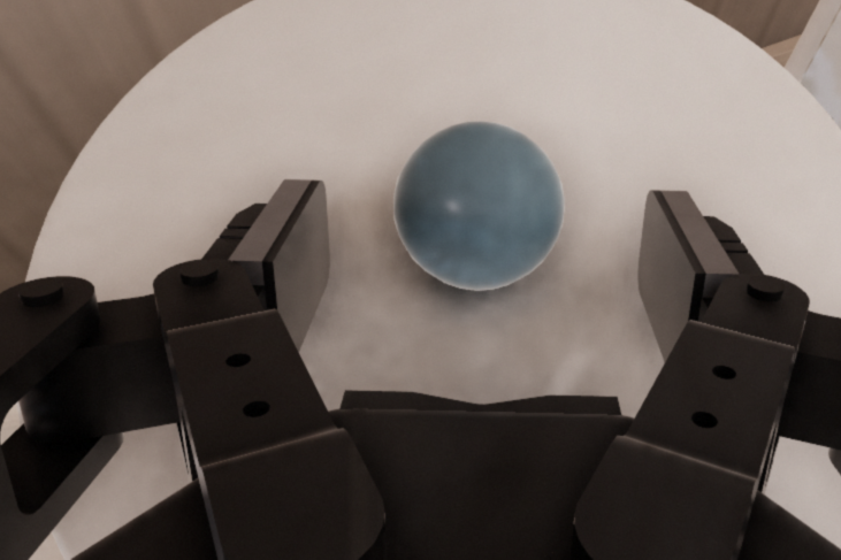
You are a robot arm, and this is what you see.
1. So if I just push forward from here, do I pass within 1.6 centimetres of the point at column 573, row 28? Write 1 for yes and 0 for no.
0
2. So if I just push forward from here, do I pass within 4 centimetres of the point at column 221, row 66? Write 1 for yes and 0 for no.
0
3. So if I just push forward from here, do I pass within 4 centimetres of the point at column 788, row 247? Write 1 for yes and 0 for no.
0
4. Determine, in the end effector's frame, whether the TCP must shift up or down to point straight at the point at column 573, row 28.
up
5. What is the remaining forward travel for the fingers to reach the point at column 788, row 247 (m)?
approximately 0.013 metres
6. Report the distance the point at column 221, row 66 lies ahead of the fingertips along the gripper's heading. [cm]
approximately 4.9 centimetres
